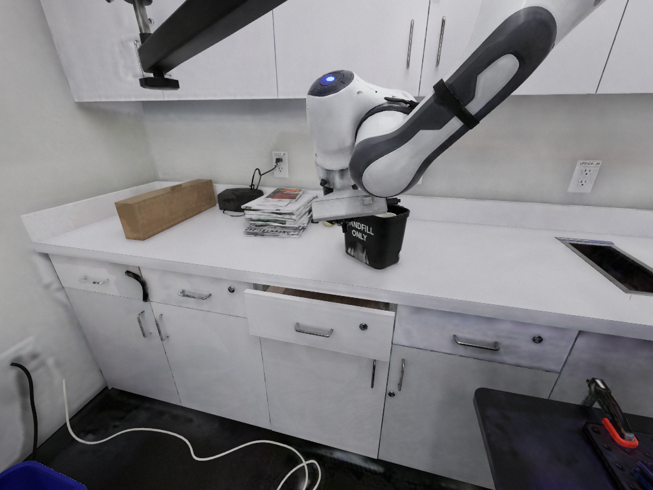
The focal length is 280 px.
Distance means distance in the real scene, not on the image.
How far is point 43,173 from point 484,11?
137.8 cm

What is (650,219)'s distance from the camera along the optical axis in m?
1.020

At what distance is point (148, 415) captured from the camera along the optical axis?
1298 millimetres

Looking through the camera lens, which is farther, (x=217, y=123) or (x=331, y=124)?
(x=217, y=123)

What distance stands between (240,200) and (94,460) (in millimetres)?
1204

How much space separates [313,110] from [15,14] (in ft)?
3.962

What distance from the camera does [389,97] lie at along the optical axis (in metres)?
0.404

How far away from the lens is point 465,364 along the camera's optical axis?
780mm

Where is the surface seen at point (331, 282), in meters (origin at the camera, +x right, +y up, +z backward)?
(0.014, -0.101, -0.751)

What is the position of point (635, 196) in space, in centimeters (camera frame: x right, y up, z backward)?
(112.5, 17.5, -102.3)

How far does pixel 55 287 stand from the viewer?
3.543 feet

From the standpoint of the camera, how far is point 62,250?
3.180 feet

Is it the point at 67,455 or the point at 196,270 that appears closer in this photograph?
the point at 196,270

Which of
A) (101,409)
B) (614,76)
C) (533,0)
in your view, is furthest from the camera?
(101,409)

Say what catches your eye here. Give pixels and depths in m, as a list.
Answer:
- cabinet door [222,383]: 1.092 m

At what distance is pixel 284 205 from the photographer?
1074 mm

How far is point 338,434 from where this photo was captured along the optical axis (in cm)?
103.8

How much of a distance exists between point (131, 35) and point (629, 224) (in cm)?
187.0
